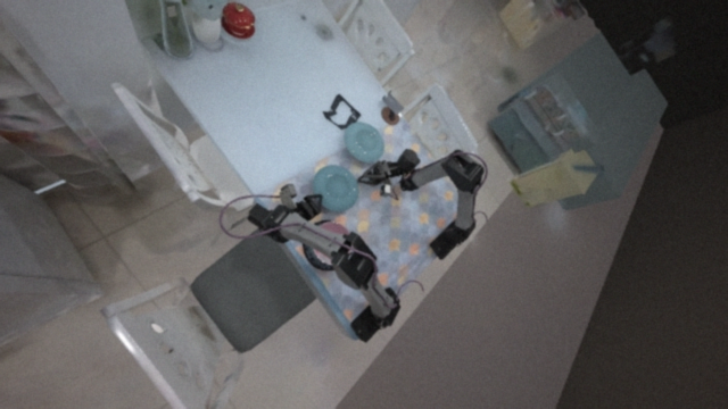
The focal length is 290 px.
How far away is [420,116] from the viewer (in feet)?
4.659

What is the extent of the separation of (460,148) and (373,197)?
0.494 metres

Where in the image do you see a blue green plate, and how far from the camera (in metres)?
(364, 145), 1.148 metres

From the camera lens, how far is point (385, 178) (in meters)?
1.115

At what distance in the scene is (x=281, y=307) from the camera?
1.207 meters

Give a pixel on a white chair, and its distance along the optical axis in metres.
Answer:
(247, 298), 1.162 metres

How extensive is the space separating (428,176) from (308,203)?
0.451 m

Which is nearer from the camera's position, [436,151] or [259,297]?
[259,297]

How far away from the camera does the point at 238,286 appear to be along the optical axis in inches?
45.64

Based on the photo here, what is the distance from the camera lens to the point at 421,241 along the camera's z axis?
122.7 cm

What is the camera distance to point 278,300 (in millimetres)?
1209

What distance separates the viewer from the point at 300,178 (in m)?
1.072

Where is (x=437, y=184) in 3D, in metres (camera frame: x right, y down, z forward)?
(0.341, -0.093, 1.352)

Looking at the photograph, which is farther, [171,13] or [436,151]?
[436,151]

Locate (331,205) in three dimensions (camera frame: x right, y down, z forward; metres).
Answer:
(-0.114, 0.002, 1.025)

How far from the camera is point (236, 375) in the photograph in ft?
3.005

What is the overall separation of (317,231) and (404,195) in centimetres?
61.5

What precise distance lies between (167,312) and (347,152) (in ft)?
2.640

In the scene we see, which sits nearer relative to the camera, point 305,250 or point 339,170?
point 305,250
